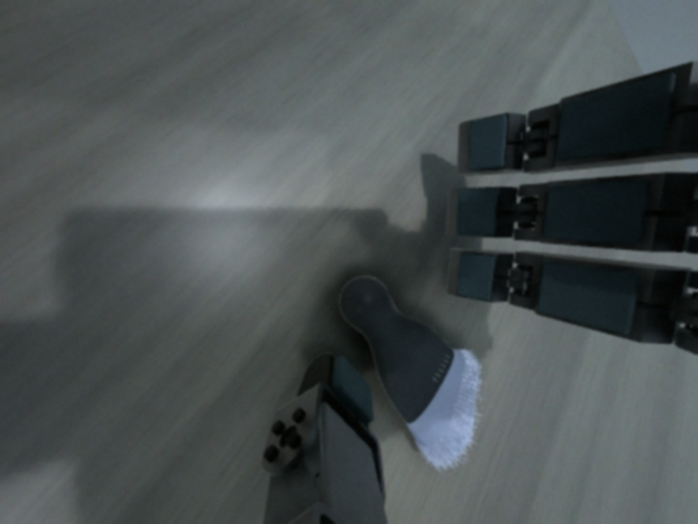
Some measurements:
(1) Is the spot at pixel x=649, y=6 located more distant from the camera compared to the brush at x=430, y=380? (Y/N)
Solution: Y.
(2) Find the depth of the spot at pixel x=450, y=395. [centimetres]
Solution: It's roughly 14.2 centimetres from the lens.
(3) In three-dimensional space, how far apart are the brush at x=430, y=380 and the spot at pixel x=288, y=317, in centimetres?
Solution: Straight line: 7.5 centimetres.
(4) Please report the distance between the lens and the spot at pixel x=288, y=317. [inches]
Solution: 5.0 inches from the camera.
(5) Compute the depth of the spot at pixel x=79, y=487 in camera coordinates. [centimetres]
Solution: 9.1 centimetres, roughly.
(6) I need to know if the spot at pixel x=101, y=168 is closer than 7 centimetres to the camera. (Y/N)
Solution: N.
